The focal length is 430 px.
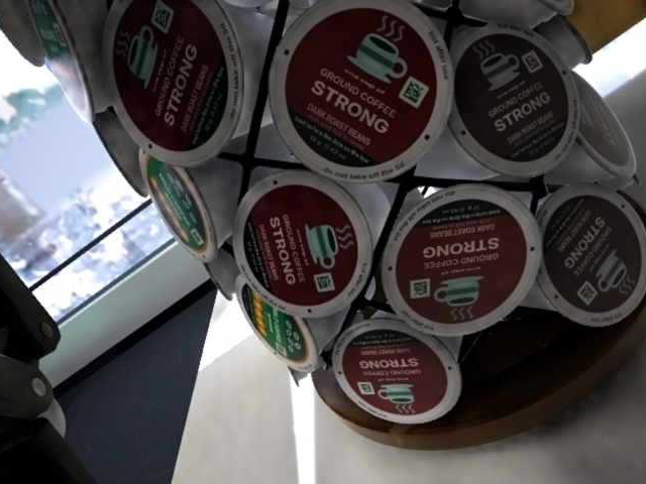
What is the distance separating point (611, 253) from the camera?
151 mm

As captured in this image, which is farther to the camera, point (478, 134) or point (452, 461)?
point (452, 461)

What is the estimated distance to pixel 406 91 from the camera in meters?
0.11

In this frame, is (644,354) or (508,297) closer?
(508,297)

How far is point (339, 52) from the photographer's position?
0.372ft

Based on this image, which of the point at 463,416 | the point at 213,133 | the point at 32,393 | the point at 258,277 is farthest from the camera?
the point at 463,416

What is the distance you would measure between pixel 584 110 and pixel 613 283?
6.3 centimetres

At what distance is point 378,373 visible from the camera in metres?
0.16

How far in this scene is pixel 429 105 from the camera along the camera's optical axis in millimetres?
114

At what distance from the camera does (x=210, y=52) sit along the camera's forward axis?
110 mm

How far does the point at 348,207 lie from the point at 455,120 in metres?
0.04

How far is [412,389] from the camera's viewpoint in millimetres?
159

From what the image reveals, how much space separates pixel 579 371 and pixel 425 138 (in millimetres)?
106

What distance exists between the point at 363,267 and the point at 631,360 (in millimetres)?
119

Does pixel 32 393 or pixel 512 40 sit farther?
pixel 512 40

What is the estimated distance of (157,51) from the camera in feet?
0.38

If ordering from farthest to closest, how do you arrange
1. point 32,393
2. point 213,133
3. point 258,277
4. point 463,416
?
point 463,416 → point 258,277 → point 213,133 → point 32,393

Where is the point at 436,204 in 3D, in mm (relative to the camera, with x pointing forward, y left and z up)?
(131, -35, 12)

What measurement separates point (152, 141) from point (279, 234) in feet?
0.16

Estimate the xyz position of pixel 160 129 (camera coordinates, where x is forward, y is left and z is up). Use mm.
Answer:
(126, 48, 33)

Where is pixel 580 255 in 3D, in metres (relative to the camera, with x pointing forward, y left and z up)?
(0.148, -0.089, -0.005)

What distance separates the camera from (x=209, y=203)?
0.466 feet

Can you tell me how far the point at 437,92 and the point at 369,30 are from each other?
0.02 meters
